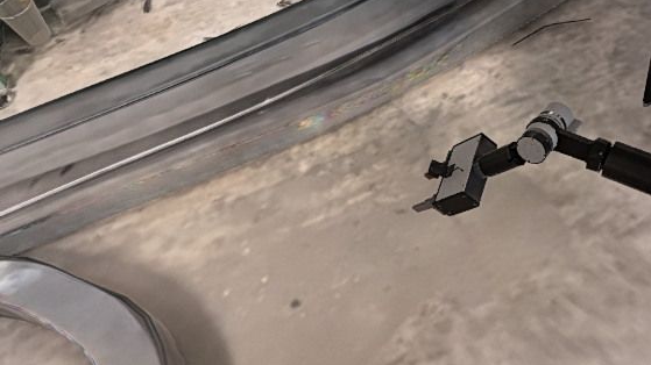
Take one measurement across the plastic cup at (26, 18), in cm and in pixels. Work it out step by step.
True size ≈ 9.7 cm
Edges: (11, 27), (39, 12)
Apparent size = √((39 − 11)² + (27 − 12)²) = 32 px
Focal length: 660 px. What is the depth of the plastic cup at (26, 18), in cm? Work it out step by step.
Distance = focal length × true size / apparent size = 660 × 9.7 / 32 = 200.1 cm
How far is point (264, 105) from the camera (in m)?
1.65
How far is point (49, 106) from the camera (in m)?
1.69
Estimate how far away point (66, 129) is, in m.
1.64
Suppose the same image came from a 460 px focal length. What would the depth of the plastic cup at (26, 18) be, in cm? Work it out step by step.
Distance = focal length × true size / apparent size = 460 × 9.7 / 32 = 139.4 cm
